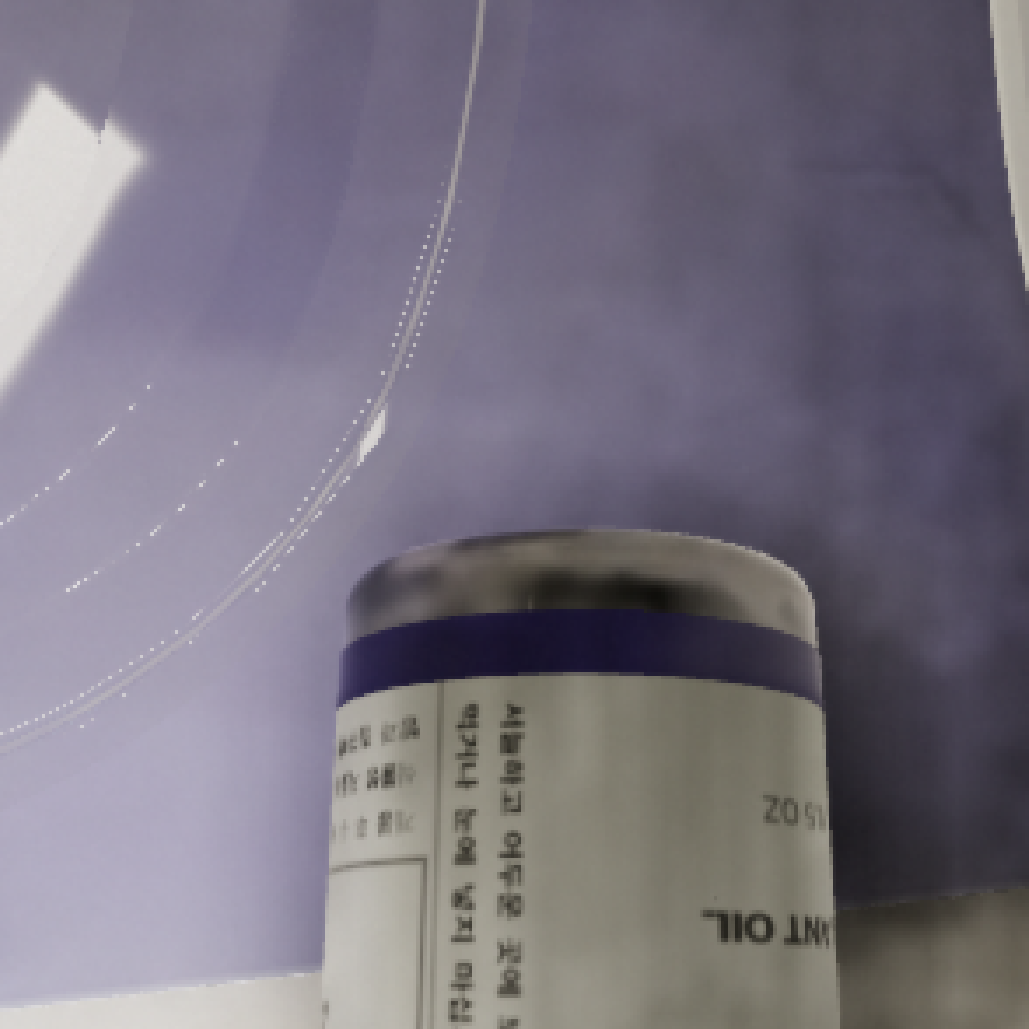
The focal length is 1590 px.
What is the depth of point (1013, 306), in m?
0.111
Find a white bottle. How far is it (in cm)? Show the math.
Location: (673, 960)
Opposite edges: (329, 892), (832, 892)
Size in pixels = 832 − 329 = 503 px
True size ≈ 2.2 cm
Depth = focal length × true size ÷ size in pixels = 1590 × 2.2 ÷ 503 = 7.0 cm
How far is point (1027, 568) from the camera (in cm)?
10.4
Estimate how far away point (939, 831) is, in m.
0.099
